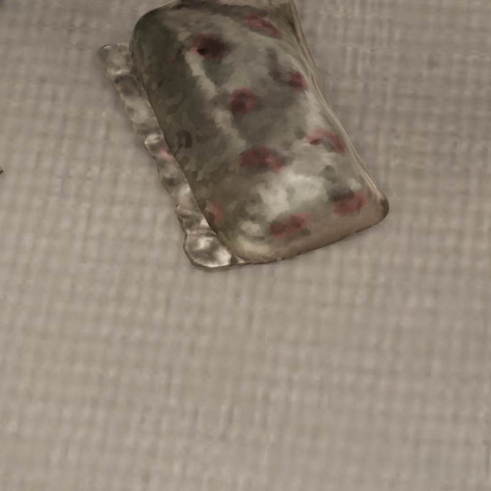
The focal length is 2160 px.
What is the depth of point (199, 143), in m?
1.047
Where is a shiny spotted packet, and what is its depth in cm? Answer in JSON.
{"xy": [177, 75], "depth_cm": 106.3}
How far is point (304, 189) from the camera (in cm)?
101.6
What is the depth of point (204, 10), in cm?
107.7
